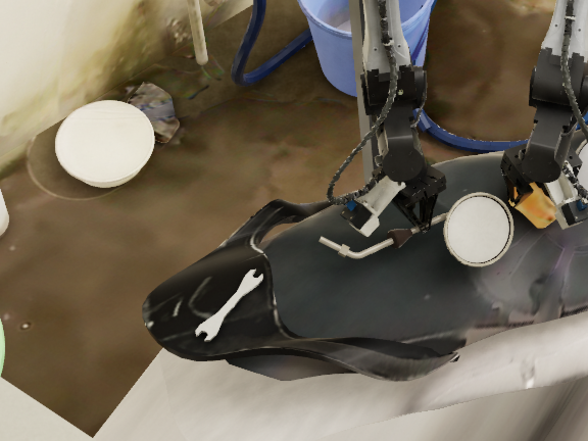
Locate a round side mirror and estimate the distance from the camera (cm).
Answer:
[483,245], 422.2 cm

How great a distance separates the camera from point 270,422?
14.049 ft

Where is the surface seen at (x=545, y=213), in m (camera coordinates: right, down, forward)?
(0.366, -0.010, 4.316)

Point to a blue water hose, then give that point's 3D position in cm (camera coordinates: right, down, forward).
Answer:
(251, 79), at (-7.8, -26.0, 546.1)

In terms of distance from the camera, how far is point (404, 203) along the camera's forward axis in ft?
13.770

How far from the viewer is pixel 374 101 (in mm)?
4115

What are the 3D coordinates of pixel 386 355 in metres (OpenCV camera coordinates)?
(0.130, 0.191, 4.192)

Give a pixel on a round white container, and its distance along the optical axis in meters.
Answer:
[86, 135], 5.412 meters

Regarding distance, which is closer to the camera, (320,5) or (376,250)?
(376,250)

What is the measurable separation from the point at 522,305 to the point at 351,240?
264mm

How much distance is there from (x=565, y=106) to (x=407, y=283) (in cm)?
34.4

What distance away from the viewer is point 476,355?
14.057ft

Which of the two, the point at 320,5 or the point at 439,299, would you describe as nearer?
the point at 439,299

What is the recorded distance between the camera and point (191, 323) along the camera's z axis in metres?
4.204

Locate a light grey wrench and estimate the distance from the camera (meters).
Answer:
(208, 328), 4.188 meters

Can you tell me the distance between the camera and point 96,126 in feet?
17.787

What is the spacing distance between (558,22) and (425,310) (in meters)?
0.457

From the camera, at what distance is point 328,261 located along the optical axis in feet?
14.049

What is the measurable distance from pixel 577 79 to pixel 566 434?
0.552 metres

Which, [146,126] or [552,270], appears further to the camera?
[146,126]

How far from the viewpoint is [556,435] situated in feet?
14.232
